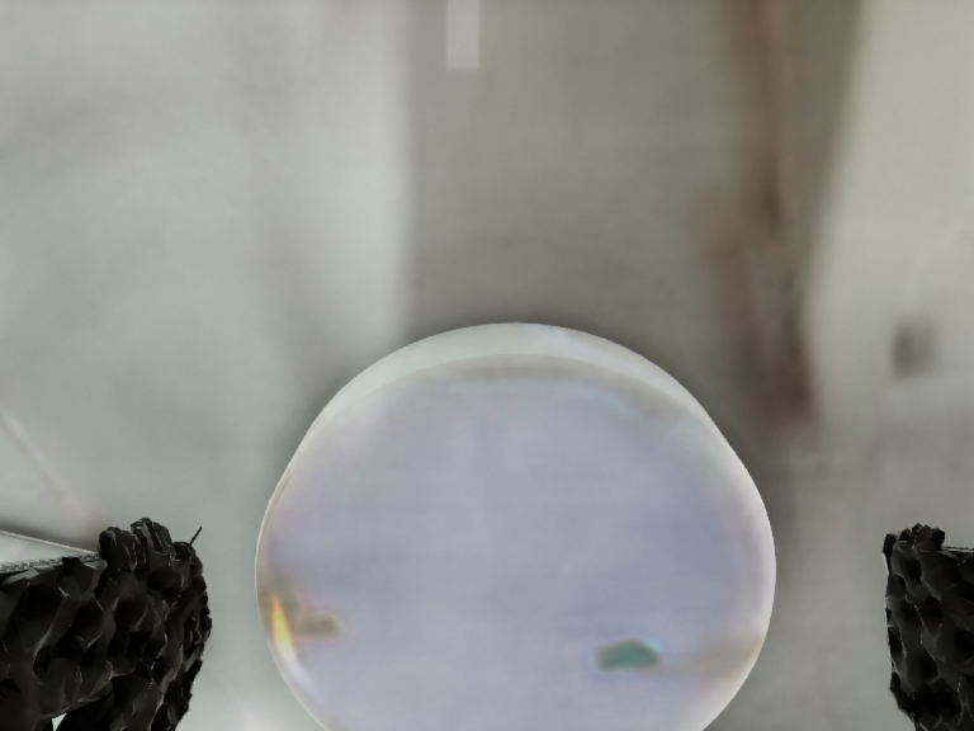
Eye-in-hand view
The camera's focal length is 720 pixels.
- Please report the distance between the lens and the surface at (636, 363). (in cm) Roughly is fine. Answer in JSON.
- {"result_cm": 9}
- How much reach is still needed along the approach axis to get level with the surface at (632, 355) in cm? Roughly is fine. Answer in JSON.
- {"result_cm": 1}
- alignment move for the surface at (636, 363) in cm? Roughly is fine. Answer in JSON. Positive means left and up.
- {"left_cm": -1, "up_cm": 3}
